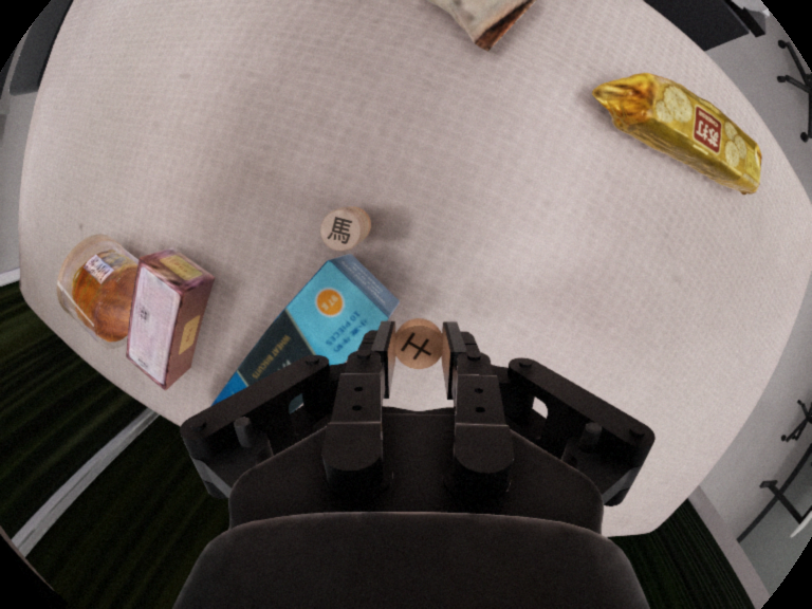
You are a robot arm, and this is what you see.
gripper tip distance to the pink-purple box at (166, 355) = 21 centimetres
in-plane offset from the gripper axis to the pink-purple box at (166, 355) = 20 centimetres to the left, 4 centimetres down
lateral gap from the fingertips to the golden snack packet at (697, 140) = 20 centimetres to the right
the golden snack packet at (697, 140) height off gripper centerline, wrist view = 14 centimetres up
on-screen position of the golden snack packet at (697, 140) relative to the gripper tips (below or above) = above
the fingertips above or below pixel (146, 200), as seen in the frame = below
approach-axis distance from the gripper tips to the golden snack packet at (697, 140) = 4 centimetres
